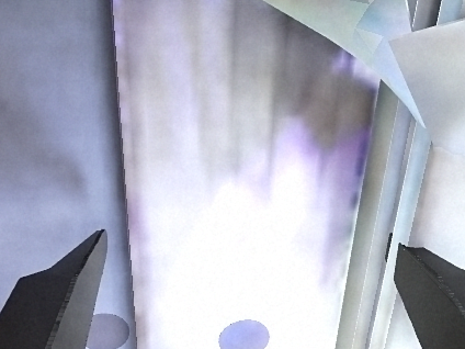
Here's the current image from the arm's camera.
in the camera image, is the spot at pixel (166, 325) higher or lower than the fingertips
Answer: Lower
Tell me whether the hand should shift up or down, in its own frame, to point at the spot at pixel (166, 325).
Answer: Down
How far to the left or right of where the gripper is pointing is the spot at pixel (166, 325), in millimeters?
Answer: Left by 25 millimeters
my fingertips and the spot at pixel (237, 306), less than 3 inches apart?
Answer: Yes
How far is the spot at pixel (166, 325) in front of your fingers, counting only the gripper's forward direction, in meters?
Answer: 0.009 meters
